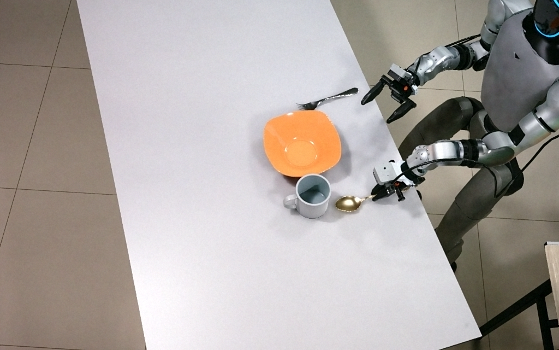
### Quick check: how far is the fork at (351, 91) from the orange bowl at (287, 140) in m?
0.25 metres.

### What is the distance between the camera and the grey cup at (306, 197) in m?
1.59 metres.

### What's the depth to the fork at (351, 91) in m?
1.75 metres.

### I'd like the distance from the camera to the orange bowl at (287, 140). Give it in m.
1.66 metres.

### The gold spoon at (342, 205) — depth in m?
1.57 metres.

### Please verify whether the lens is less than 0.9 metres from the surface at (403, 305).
No.

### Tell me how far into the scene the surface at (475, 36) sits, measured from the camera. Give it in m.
1.70 metres.

